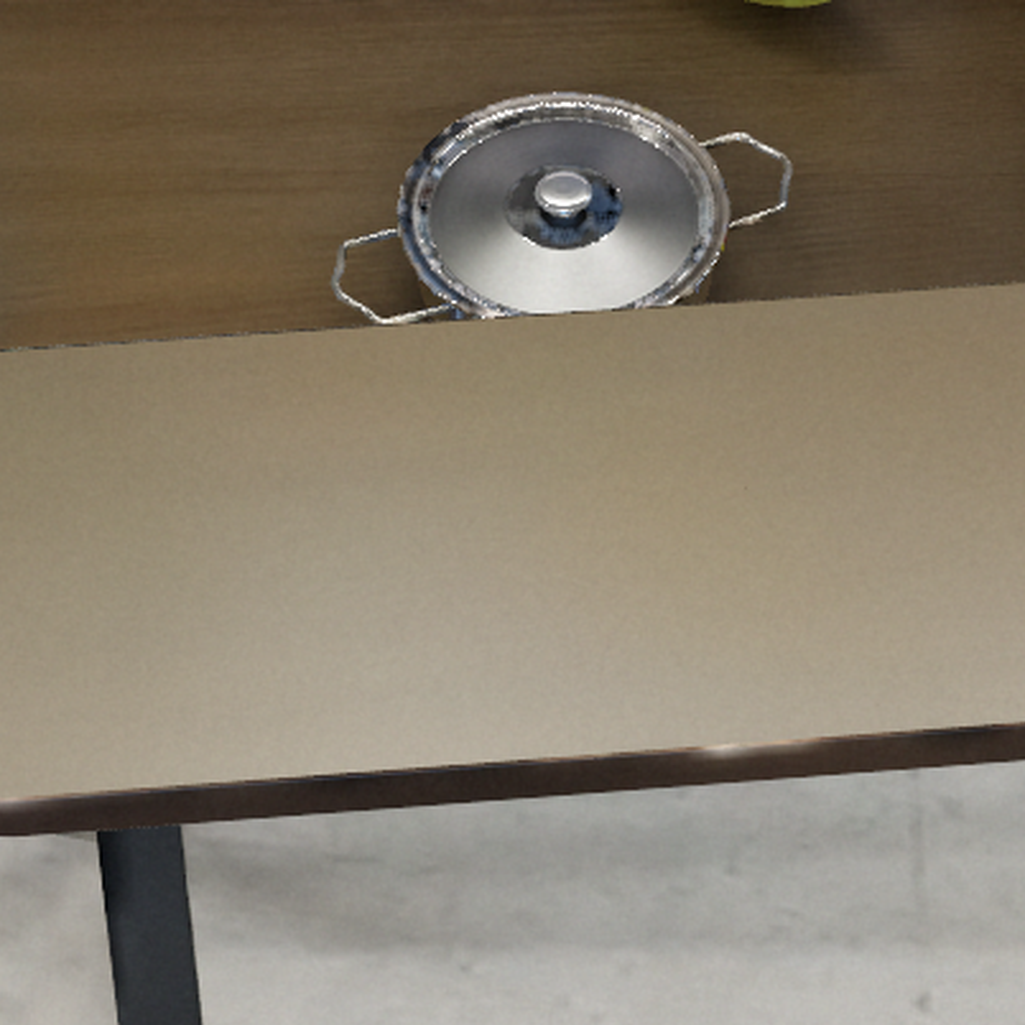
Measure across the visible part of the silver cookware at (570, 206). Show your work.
Physical size ~ 9.1 cm
Endpoints: (413, 217), (713, 197)
Apparent size = sqrt((713 - 413)**2 + (217 - 197)**2) = 301 px
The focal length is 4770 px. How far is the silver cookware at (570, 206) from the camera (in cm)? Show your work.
Depth = focal length * physical size / apparent size = 4770 * 9.1 / 301 = 144.2 cm
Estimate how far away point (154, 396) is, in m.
1.253
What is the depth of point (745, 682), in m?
1.202
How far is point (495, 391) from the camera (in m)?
1.257
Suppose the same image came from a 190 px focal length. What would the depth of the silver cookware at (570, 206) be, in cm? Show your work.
Depth = focal length * physical size / apparent size = 190 * 9.1 / 301 = 5.7 cm
